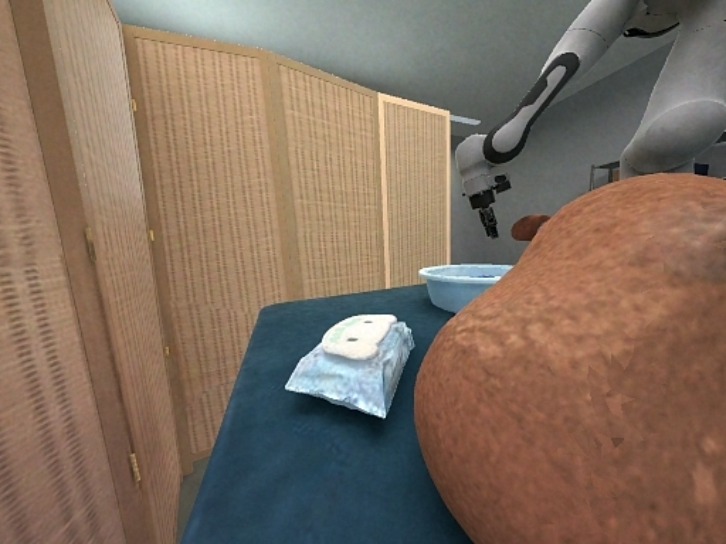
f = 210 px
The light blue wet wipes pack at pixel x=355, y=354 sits 0.213 m from the camera.
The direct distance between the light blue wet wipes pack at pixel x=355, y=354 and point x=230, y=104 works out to 1.081 m.
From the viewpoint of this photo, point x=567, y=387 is 0.075 m away.
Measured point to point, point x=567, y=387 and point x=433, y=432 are 0.060 m apart.
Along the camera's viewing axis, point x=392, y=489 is 0.142 m out.
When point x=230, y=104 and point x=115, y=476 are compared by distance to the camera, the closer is point x=115, y=476.
